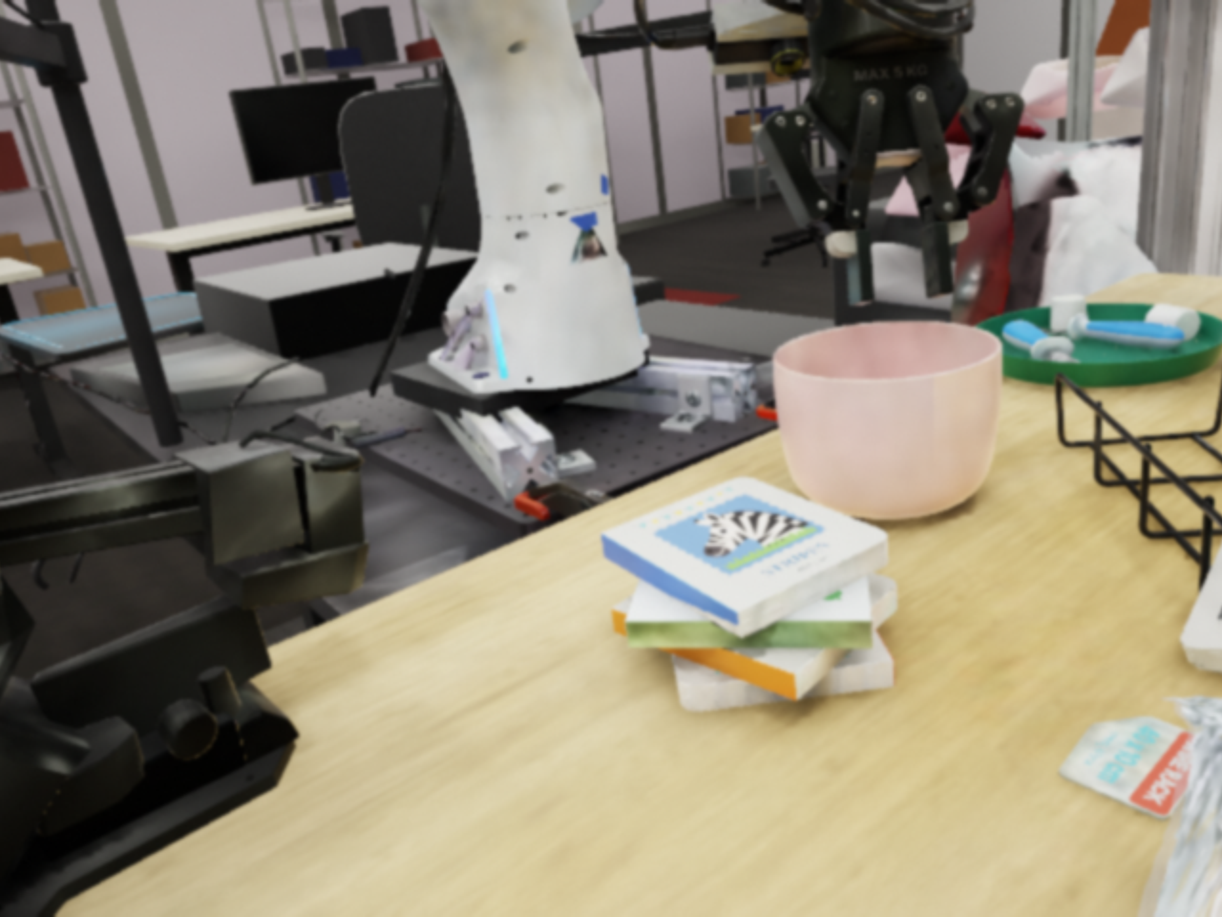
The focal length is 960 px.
- Given the white board book located at (657, 612) and the pink container, return the one farther from the camera.
- The pink container
- Does the pink container fit in 5 centimeters of space side to side?
- No
- How far apart are the white board book located at (657, 612) and the pink container located at (879, 446) in real space, point to point in centimeters?
- 17.6 centimeters
